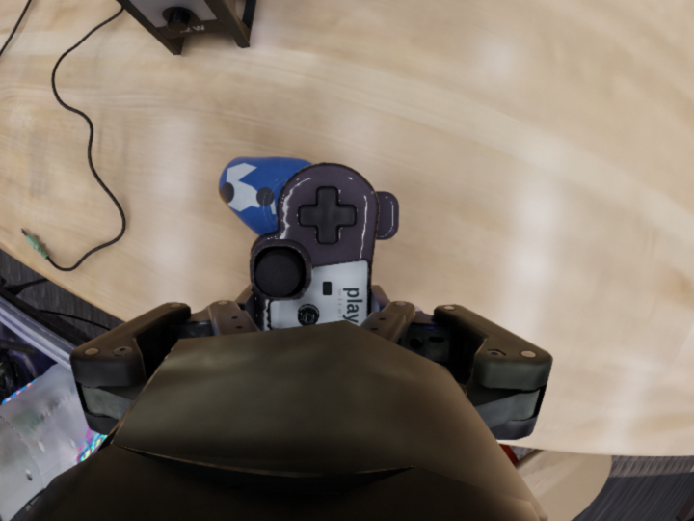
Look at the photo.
| depth to the spot at pixel (665, 450) | 9.8 inches |
| depth to the spot at pixel (407, 291) | 9.3 inches |
| distance from camera to the spot at pixel (339, 113) | 8.7 inches |
| depth to the spot at pixel (602, 165) | 8.4 inches |
| nearer of the spot at pixel (324, 242) and the spot at pixel (39, 179) | the spot at pixel (324, 242) |
